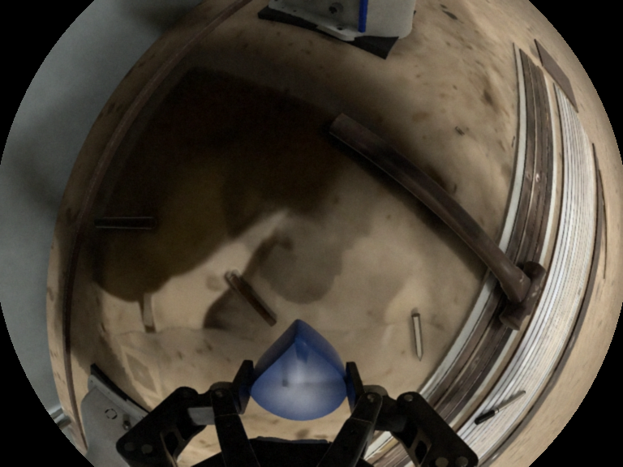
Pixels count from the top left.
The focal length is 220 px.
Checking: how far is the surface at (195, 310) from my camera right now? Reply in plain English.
Depth: 0.207 m.

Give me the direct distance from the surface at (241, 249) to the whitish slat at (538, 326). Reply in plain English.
roughly 0.484 m

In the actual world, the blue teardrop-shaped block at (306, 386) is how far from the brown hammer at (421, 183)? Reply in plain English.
Straight line: 0.192 m.

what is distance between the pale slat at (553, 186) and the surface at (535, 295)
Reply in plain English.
I get 0.223 m.

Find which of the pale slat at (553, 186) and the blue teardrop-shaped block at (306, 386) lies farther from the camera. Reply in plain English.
I'd go with the pale slat.

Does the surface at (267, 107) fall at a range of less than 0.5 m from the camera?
Yep

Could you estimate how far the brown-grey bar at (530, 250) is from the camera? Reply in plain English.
About 0.207 m from the camera.

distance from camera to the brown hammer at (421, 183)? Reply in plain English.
I'd estimate 0.187 m.

